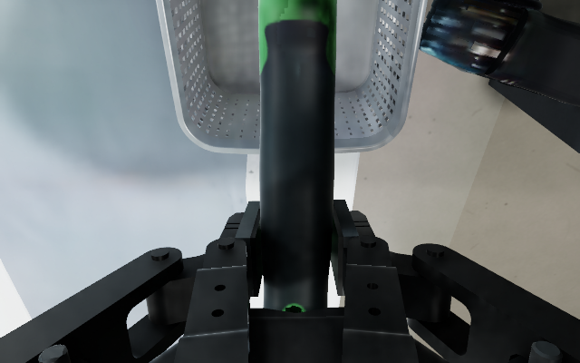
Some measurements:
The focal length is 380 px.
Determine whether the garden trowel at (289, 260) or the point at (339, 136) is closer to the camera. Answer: the garden trowel at (289, 260)
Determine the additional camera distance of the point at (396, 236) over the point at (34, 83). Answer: about 1.069m
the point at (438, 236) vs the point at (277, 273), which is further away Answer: the point at (438, 236)
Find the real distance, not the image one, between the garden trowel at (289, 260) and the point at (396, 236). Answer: about 1.221m
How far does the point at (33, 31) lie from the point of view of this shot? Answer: about 0.201m
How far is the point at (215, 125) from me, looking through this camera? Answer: about 0.187m
